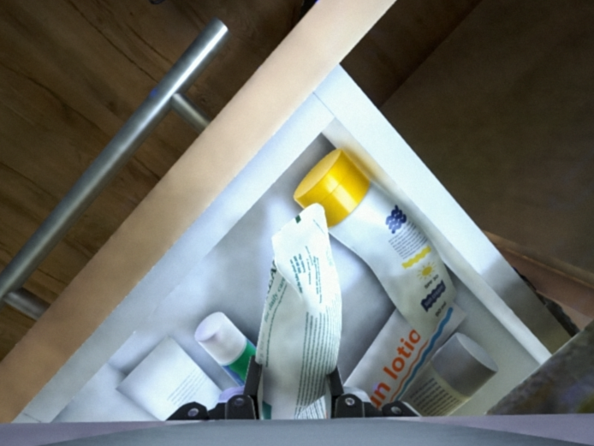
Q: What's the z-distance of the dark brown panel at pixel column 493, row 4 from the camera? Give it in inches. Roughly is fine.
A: 27
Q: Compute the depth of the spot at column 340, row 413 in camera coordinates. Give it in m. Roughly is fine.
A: 0.13
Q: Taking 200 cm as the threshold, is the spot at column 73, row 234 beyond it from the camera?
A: nope
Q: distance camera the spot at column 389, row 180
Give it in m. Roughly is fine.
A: 0.16
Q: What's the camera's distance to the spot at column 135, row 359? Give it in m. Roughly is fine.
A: 0.21
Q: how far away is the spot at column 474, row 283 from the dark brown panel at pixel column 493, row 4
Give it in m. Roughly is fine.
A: 0.77
